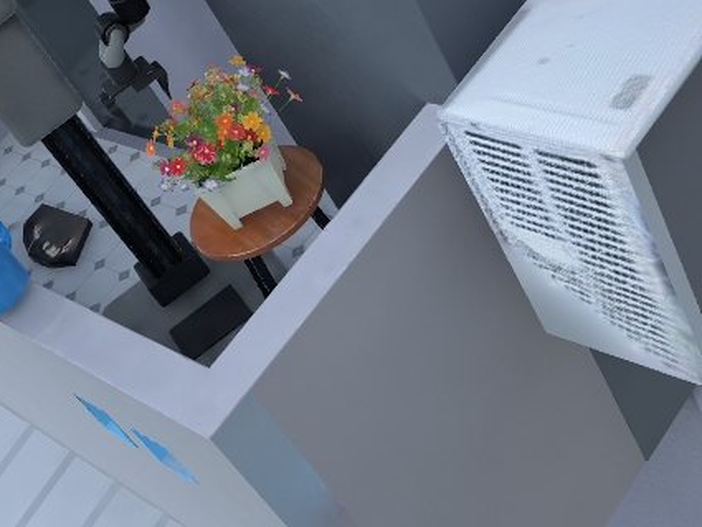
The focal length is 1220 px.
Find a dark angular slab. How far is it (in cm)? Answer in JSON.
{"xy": [52, 246], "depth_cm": 394.1}
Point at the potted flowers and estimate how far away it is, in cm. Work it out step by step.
Position in the image: (238, 156)
Edge pixels: (208, 69), (226, 222)
Apparent size = sqrt((226 - 208)**2 + (222 - 69)**2) = 154 px
Real size ~ 30.0 cm
Distance from the camera = focal length * real size / apparent size = 1220 * 30.0 / 154 = 237.7 cm
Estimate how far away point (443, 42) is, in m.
2.033
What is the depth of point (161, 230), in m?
3.060
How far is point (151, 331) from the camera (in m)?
3.133
